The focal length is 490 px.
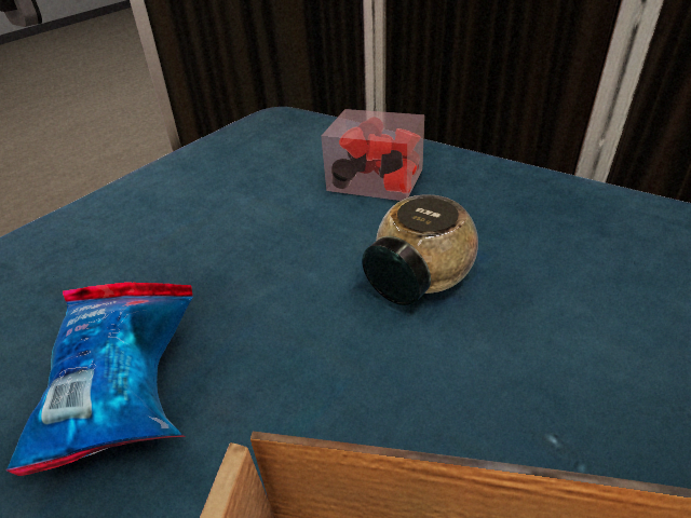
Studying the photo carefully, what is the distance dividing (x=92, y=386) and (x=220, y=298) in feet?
0.542

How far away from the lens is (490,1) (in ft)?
2.900

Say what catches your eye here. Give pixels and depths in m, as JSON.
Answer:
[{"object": "blue snack bag", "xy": [120, 397], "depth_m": 0.348}, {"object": "jar", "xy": [443, 219], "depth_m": 0.457}, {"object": "clear plastic container", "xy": [393, 142], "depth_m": 0.571}]

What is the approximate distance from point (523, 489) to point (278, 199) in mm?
480

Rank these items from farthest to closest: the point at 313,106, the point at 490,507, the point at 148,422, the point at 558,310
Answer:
1. the point at 313,106
2. the point at 558,310
3. the point at 148,422
4. the point at 490,507

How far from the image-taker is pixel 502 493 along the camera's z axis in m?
0.239

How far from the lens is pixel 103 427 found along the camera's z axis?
340 mm

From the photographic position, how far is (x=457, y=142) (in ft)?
3.557

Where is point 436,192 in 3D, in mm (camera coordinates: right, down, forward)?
(115, -84, 626)

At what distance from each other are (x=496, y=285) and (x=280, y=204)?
11.40 inches

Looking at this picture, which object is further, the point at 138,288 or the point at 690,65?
the point at 690,65

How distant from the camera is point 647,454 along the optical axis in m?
0.346

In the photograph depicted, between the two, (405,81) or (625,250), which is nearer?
(625,250)

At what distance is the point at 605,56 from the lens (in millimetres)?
812

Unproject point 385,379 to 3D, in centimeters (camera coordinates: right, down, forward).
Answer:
(3.3, 10.0, 40.7)

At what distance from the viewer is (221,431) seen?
378 mm

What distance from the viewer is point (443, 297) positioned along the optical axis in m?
0.478

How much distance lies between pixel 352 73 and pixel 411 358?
0.866 m
